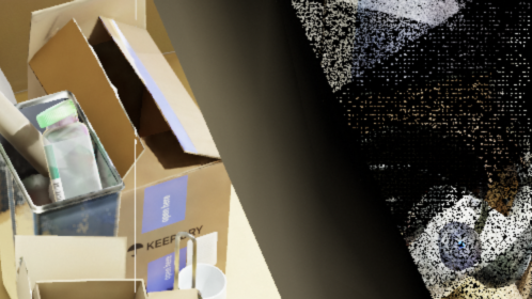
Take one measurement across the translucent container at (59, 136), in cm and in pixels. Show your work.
Physical span ≈ 7.1 cm
Edges: (46, 159), (92, 148)
Span in pixels = √((92 − 46)² + (159 − 148)²) = 47 px
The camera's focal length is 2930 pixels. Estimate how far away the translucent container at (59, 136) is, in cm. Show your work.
Depth = focal length × physical span ÷ span in pixels = 2930 × 7.1 ÷ 47 = 442.6 cm
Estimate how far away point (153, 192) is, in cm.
445.2
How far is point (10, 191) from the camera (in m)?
4.398
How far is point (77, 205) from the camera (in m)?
4.300
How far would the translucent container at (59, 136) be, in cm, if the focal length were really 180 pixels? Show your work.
Depth = focal length × physical span ÷ span in pixels = 180 × 7.1 ÷ 47 = 27.2 cm
